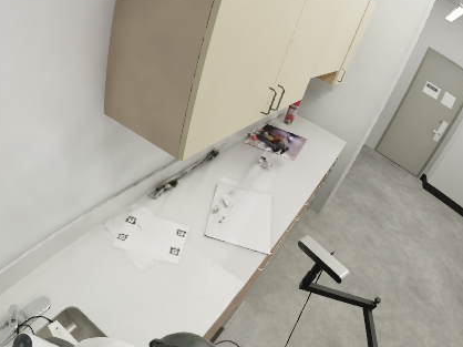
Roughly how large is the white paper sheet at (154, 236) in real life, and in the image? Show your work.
Real span: about 27.9 cm
Edges: (120, 227), (183, 245)
Span in the image = sqrt((183 - 120)^2 + (245 - 227)^2) = 66 px
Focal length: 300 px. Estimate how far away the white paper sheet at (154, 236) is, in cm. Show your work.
Distance = focal length * real span / span in the image = 300 * 27.9 / 66 = 126.8 cm
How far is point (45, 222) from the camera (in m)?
0.870
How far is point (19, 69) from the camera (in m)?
0.517
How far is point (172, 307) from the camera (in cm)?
98.7
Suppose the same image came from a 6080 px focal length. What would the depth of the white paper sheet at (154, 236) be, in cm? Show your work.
Distance = focal length * real span / span in the image = 6080 * 27.9 / 66 = 2570.2 cm
